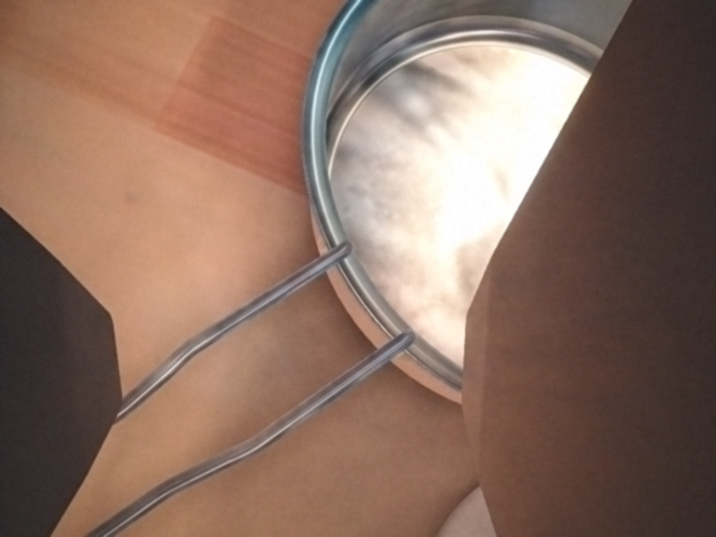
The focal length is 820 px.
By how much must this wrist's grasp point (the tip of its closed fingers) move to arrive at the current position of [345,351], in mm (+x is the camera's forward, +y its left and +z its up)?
(65, -5, -6)

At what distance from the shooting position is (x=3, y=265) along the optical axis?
6.4cm

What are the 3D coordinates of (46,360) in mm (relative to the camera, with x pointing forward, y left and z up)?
(73, 28, -8)

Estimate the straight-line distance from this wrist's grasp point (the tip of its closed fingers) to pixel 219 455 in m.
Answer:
0.03

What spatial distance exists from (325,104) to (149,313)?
51 millimetres

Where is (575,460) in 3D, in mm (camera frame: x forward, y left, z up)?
(51, -14, -12)

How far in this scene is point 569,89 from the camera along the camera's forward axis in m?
0.19

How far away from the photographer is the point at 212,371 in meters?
0.15

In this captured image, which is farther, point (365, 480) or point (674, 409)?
point (365, 480)

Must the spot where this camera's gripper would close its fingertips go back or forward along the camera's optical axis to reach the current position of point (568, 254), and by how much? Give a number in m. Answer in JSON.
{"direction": "back", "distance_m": 0.042}

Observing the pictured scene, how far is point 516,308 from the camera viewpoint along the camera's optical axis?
0.07 m

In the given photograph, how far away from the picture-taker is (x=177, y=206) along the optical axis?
160 mm

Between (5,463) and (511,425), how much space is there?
4.1 cm

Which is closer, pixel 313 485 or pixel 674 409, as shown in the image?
pixel 674 409

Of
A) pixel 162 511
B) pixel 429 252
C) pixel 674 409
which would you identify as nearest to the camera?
pixel 674 409

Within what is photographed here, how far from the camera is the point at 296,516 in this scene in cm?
14.7

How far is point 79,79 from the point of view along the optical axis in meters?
0.16

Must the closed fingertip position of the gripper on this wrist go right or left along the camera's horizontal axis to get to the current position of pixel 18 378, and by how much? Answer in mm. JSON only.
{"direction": "left", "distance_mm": 20}

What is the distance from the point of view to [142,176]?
6.31 inches

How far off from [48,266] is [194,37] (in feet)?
0.36

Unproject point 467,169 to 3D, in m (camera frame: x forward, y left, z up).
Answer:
(0.175, -0.023, 0.021)

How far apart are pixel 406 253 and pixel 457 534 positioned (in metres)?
0.06

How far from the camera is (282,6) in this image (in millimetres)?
178

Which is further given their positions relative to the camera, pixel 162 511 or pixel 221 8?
pixel 221 8

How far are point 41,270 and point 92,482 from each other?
8.2 cm

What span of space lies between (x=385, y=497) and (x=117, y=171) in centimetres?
8.1

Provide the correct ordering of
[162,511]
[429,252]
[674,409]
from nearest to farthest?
[674,409]
[162,511]
[429,252]
